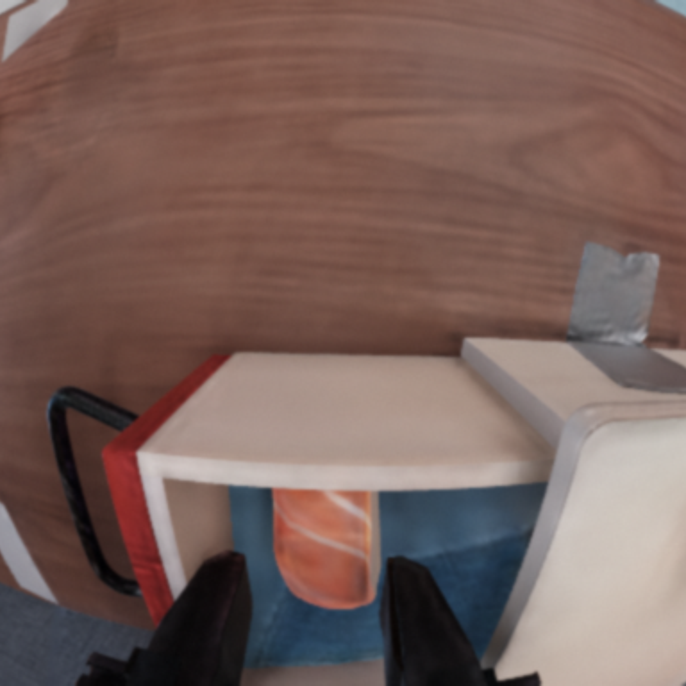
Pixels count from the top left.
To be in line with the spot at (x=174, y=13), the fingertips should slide 7 cm to the left.
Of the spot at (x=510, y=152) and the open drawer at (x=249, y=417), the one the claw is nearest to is the open drawer at (x=249, y=417).
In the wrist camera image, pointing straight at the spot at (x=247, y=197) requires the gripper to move up.
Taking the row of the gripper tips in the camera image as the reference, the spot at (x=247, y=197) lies above it.
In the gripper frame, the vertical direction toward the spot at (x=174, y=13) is up.
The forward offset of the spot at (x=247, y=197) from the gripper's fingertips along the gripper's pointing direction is 7 cm.
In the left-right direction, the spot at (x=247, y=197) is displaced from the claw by 3 cm to the left.
